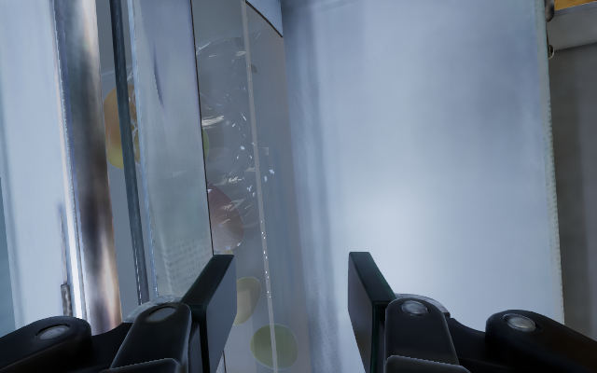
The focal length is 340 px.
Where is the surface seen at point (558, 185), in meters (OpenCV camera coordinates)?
(0.311, -0.002, 0.410)

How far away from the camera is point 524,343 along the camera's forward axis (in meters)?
0.06

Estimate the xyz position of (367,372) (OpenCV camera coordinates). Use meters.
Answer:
(0.017, 0.046, 0.084)

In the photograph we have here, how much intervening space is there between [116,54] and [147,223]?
82 mm

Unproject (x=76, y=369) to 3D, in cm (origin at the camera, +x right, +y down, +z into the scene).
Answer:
(-4.0, 3.3, 6.2)

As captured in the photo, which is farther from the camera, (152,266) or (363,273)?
(152,266)

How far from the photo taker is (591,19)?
1.051 feet

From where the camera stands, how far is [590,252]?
401 mm

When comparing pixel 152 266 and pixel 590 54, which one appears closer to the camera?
pixel 152 266

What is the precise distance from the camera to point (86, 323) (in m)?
0.07

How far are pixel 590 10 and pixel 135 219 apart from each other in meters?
0.40

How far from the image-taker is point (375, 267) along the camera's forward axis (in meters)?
0.10

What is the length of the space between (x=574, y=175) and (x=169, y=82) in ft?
1.49

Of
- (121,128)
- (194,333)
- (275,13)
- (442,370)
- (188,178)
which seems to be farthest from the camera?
(275,13)

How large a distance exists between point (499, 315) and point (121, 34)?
187mm

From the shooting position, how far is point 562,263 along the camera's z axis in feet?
1.35

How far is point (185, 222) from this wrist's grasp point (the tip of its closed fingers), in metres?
0.09

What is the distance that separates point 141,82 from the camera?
0.17m

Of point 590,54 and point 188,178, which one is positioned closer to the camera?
point 188,178

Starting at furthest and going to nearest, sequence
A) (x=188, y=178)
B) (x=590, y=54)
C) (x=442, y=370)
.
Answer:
(x=590, y=54)
(x=188, y=178)
(x=442, y=370)

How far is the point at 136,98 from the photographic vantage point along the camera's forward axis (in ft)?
0.55

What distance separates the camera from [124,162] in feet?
0.54

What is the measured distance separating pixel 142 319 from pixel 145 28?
152 millimetres

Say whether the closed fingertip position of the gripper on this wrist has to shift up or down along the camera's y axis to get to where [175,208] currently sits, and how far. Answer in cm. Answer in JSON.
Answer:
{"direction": "up", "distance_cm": 2.1}

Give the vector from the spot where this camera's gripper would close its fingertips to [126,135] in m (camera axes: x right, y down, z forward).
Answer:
(-0.080, -0.057, 0.046)

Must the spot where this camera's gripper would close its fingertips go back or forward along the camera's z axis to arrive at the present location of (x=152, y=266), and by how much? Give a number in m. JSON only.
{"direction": "forward", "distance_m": 0.050}

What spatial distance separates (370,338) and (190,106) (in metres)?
0.15
